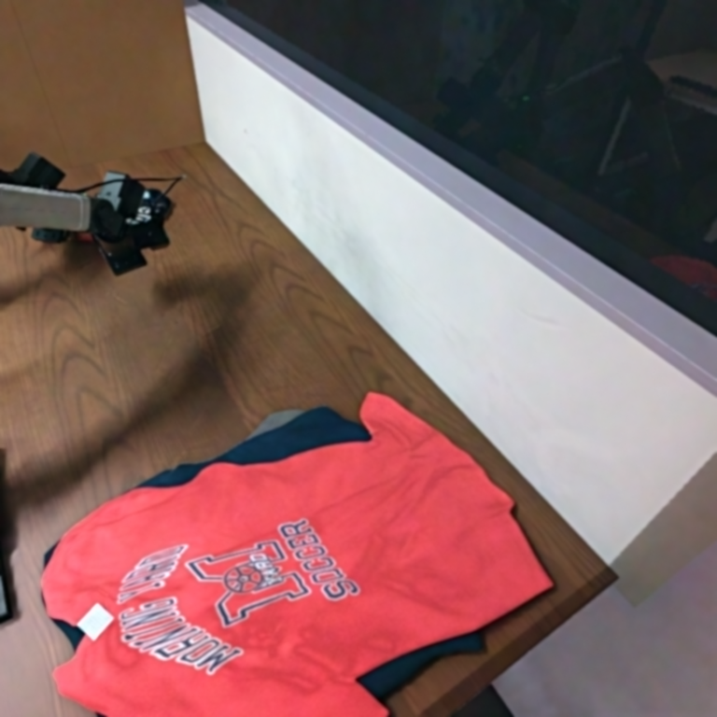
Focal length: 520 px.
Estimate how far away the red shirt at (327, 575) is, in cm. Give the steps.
True span ≈ 64.8 cm
Opposite edges: (58, 686), (512, 499)
Span in pixels = √((512 − 58)² + (686 − 499)²) = 491 px
Distance from the camera = focal length × true span ÷ span in pixels = 520 × 64.8 ÷ 491 = 68.6 cm
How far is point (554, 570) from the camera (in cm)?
76.1
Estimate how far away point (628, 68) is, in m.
0.552
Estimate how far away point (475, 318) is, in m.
0.830
